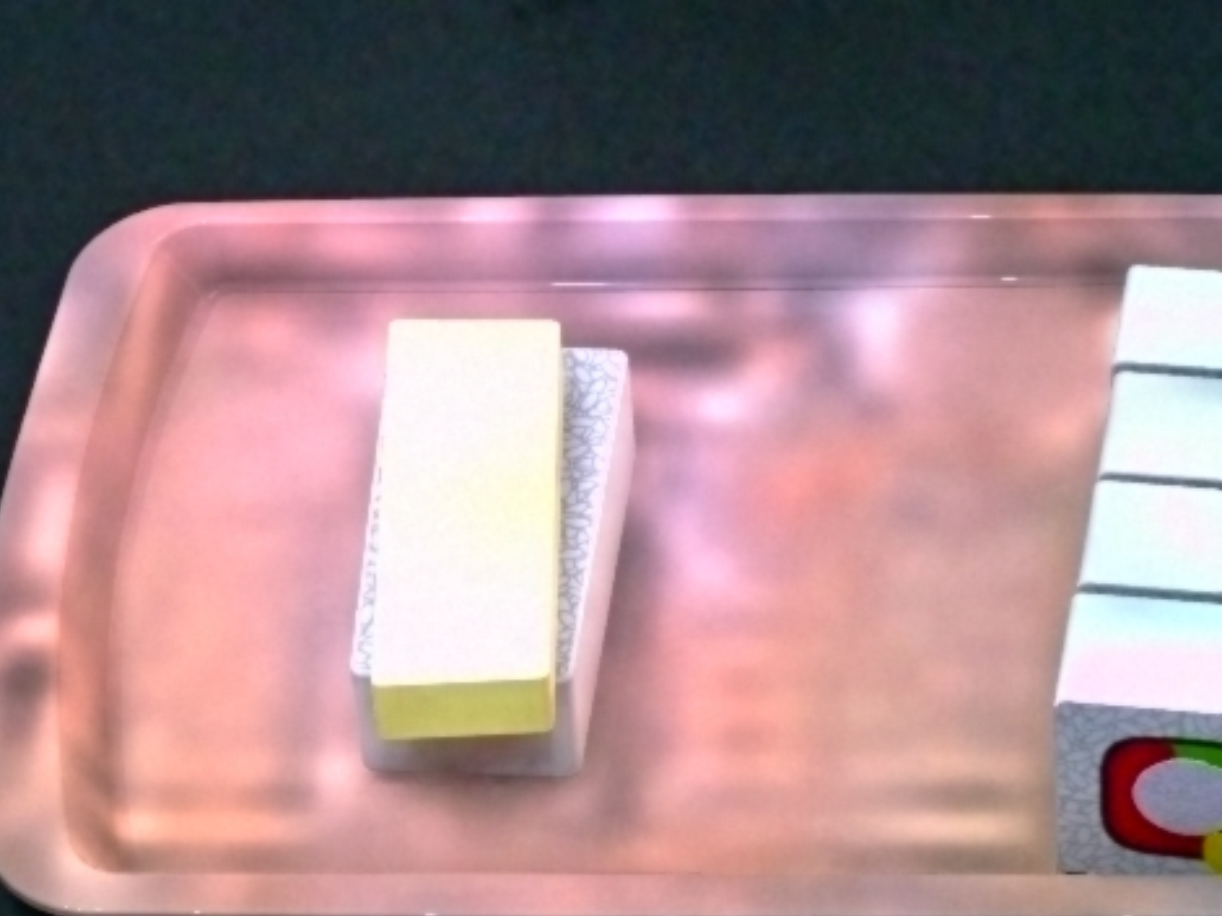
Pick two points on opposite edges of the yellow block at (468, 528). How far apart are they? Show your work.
Physical size ≈ 2.6 cm
Opposite edges: (379, 526), (560, 532)
Size in pixels = √((560 − 379)² + (532 − 526)²) = 181 px
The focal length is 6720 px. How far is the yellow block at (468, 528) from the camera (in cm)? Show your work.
Distance from the camera = focal length × physical size ÷ size in pixels = 6720 × 2.6 ÷ 181 = 96.5 cm
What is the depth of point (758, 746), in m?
0.986
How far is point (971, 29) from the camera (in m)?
1.095
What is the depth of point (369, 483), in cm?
103.0
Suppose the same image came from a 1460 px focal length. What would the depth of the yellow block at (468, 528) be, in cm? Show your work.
Distance from the camera = focal length × physical size ÷ size in pixels = 1460 × 2.6 ÷ 181 = 21.0 cm
